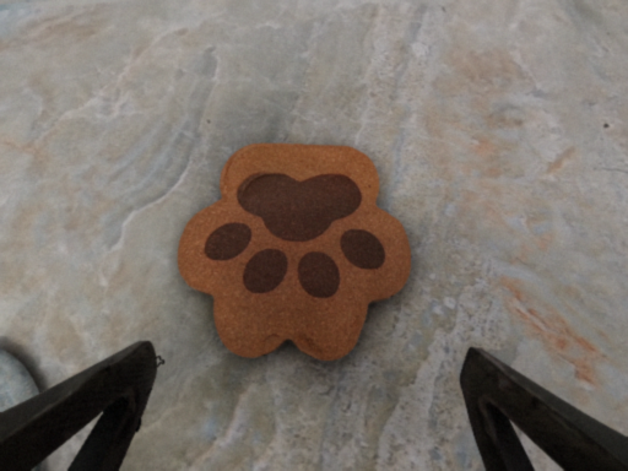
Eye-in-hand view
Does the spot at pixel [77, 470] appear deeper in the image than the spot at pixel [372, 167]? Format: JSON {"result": false}
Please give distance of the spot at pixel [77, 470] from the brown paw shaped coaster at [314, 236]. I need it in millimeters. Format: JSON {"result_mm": 119}
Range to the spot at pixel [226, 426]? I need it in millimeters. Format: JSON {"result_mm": 134}
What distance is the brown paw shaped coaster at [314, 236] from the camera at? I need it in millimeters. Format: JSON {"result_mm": 162}
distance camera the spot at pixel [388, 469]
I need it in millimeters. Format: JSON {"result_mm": 128}
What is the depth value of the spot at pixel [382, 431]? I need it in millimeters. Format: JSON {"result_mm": 133}
